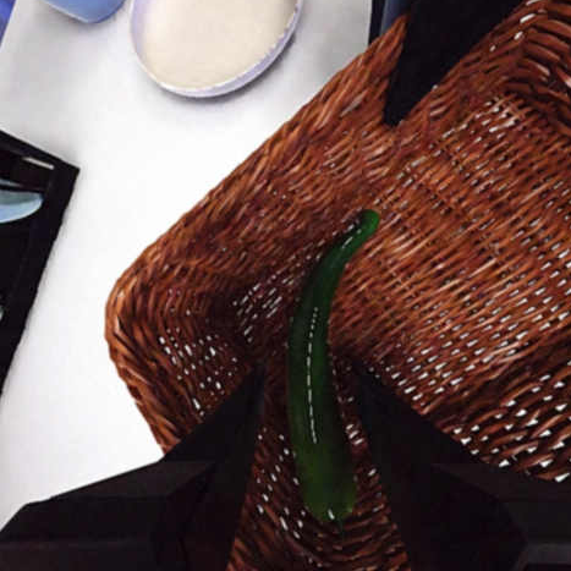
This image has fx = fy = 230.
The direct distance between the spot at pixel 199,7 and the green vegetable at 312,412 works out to 41.5 centimetres.
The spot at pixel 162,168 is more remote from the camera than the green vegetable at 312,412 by 15.6 centimetres.
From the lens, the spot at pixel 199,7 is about 25.5 centimetres away.
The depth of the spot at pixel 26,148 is 24.4 centimetres.
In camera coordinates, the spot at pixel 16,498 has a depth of 30.4 centimetres.
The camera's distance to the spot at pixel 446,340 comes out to 12.3 centimetres.
